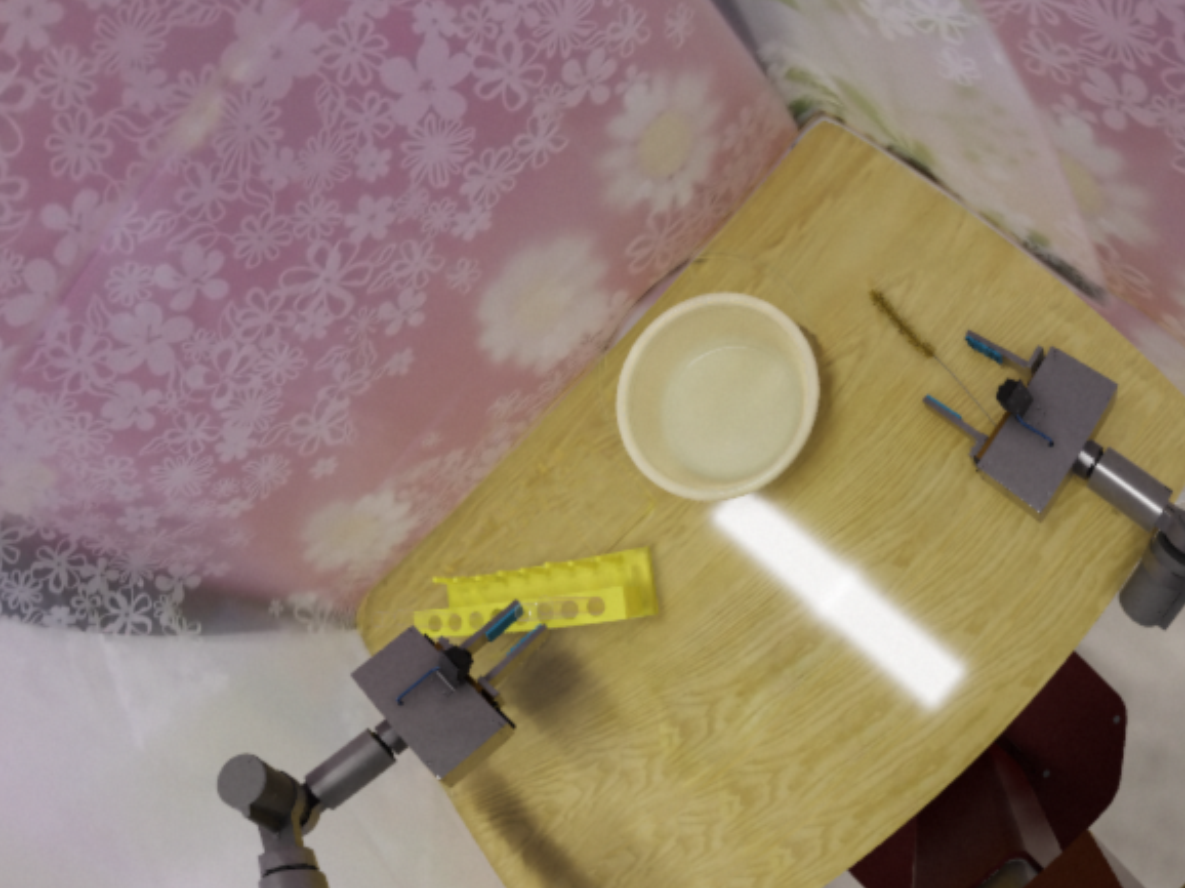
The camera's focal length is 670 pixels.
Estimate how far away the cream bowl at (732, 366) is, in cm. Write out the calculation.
Physical span ≈ 22.6 cm
Edge pixels: (670, 491), (765, 301)
Span in pixels = sqrt((765 - 670)^2 + (491 - 301)^2) = 212 px
Distance from the camera = focal length * physical span / span in pixels = 670 * 22.6 / 212 = 71.4 cm
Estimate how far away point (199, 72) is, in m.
0.402
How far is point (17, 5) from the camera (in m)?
0.301
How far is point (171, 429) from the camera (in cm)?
56.0
